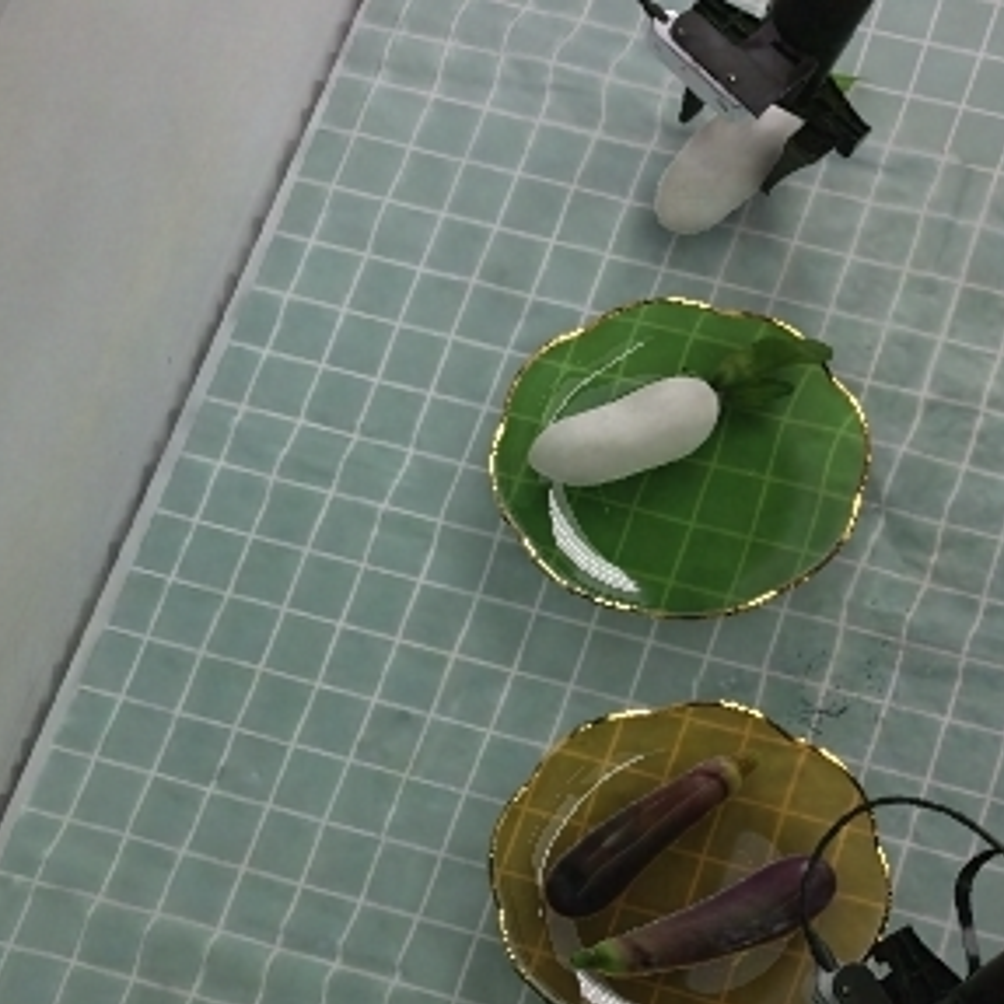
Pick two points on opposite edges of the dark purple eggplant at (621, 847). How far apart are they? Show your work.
Physical size ≈ 15.1 cm
Edge pixels: (553, 910), (723, 755)
Apparent size = √((723 - 553)² + (910 - 755)²) = 230 px
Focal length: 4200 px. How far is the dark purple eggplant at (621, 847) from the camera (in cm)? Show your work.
Distance from the camera = focal length × physical size / apparent size = 4200 × 15.1 / 230 = 275.7 cm
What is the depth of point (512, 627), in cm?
273.5
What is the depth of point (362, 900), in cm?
264.9
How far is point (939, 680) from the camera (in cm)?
269.6
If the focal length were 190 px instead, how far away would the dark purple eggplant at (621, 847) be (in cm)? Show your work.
Distance from the camera = focal length × physical size / apparent size = 190 × 15.1 / 230 = 12.5 cm
